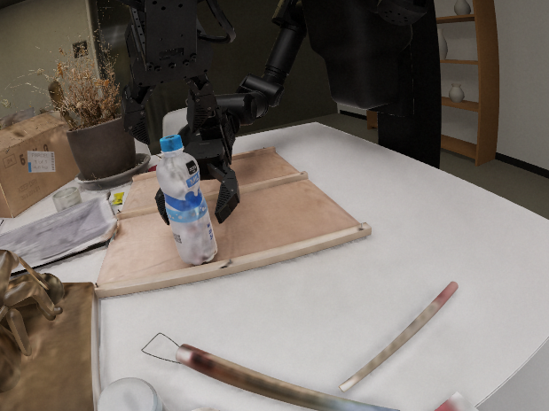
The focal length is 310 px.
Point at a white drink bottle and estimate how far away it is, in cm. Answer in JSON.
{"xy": [191, 248], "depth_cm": 44.4}
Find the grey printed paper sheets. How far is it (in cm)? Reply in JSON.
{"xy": [82, 219], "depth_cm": 64.4}
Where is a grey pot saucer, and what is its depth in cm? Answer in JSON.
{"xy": [139, 161], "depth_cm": 106.6}
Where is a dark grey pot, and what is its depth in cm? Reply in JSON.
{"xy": [108, 141], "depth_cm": 85.8}
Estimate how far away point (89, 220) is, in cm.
64.2
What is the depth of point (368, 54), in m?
0.676
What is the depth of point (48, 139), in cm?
93.4
